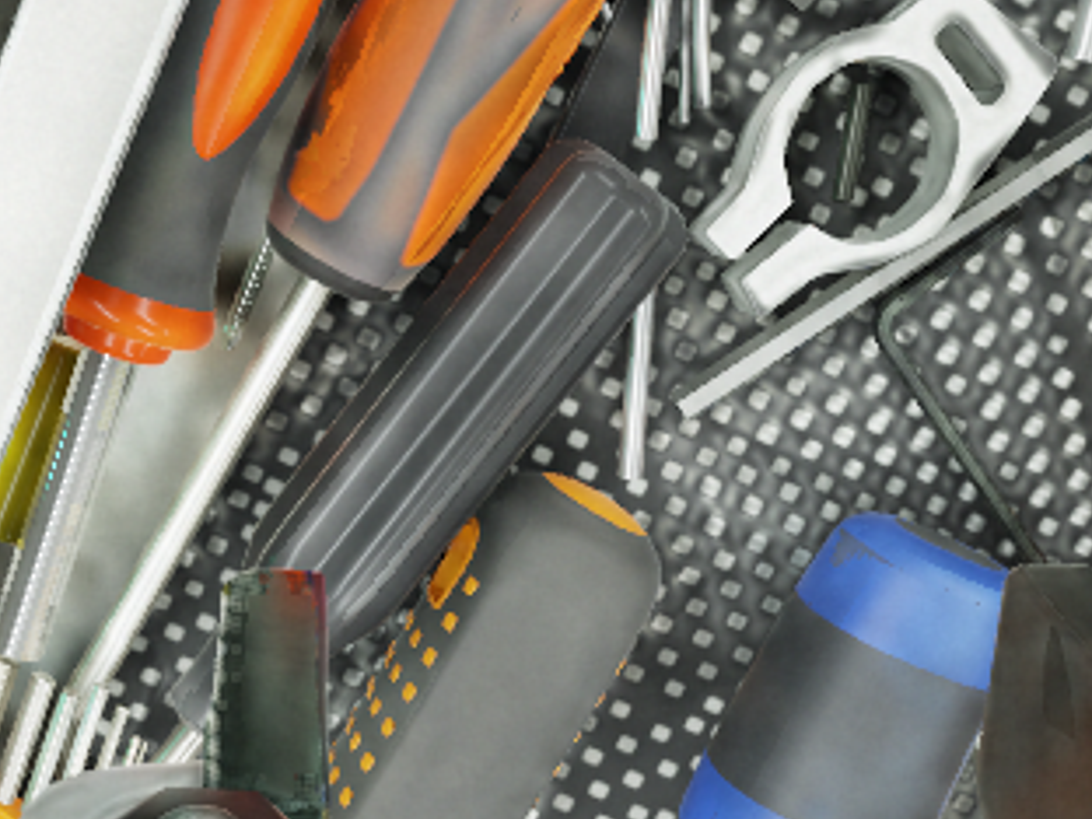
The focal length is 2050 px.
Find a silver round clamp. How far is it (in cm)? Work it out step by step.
Pixel: (995, 99)
Edges: (773, 83), (944, 220)
Apparent size = √((944 - 773)² + (220 - 83)²) = 219 px
Physical size ≈ 3.1 cm
Distance from the camera = focal length · physical size / apparent size = 2050 · 3.1 / 219 = 29.0 cm
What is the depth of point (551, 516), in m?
0.295
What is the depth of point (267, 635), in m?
0.144
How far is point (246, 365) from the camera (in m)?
0.316
